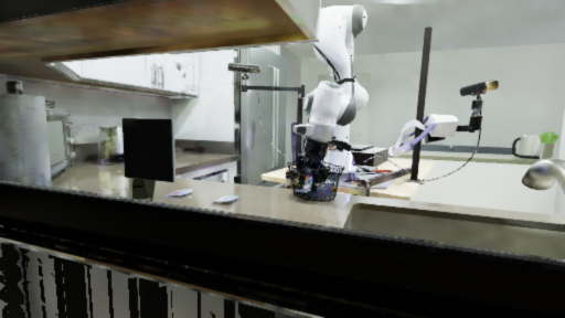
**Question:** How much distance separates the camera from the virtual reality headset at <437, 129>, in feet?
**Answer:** 4.0 feet

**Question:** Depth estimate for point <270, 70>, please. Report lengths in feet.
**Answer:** 8.2 feet

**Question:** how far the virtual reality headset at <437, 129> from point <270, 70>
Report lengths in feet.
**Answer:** 5.3 feet

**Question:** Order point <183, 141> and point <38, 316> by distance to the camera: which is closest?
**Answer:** Point <38, 316>

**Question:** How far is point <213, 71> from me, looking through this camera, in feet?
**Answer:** 7.1 feet

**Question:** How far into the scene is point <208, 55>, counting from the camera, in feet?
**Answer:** 7.2 feet

